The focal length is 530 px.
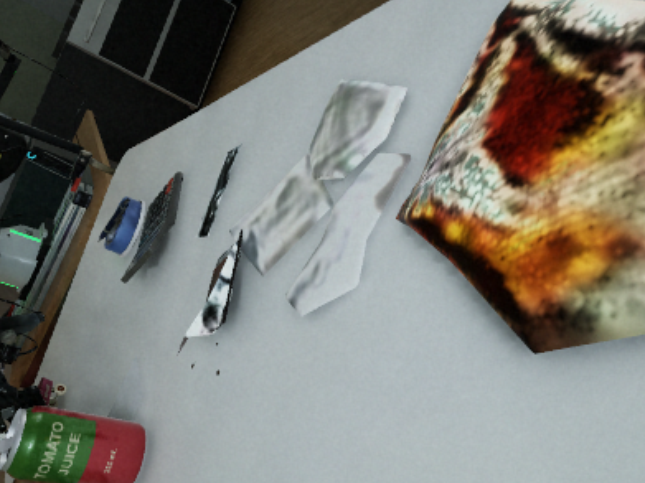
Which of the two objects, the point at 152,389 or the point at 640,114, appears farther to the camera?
the point at 152,389

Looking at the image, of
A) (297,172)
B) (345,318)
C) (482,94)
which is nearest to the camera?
(482,94)

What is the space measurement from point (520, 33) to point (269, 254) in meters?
0.255

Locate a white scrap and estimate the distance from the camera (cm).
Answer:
(363, 201), 36.0 cm

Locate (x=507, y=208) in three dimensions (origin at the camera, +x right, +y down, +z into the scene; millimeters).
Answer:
(80, -14, 238)

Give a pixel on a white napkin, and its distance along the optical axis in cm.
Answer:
[304, 210], 42.6 cm

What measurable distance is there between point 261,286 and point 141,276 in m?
0.380

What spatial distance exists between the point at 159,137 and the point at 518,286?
880 millimetres

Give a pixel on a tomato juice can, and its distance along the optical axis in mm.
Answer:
(119, 450), 504 mm

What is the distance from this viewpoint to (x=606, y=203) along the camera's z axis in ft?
0.667

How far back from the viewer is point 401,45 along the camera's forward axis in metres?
0.398

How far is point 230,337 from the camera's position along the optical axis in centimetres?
46.4

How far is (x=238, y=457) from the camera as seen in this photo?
1.270ft

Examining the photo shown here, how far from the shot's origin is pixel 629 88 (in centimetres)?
20.6

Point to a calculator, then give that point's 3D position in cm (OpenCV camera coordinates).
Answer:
(170,195), at (-20.9, -6.3, 72.5)

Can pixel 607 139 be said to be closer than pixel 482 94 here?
Yes

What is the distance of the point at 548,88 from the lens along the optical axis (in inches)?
9.40

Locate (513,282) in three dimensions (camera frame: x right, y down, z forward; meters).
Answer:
(0.079, 0.017, 0.225)

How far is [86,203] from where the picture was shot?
1329 millimetres

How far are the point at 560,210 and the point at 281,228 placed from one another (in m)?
0.264

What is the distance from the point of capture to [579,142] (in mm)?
218
